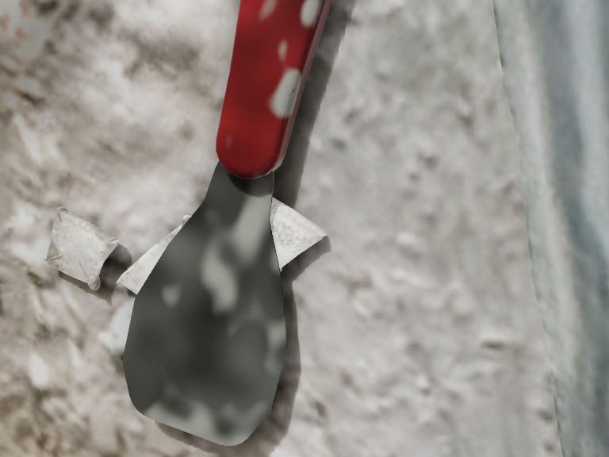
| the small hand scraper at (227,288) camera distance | 16 centimeters |
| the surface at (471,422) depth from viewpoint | 16 centimeters |
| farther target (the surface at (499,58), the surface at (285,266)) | The surface at (285,266) |
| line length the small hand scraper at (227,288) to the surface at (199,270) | 1 centimeter |
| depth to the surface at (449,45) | 15 centimeters |
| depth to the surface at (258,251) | 16 centimeters |
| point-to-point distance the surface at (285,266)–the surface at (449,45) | 8 centimeters |
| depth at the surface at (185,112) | 17 centimeters |
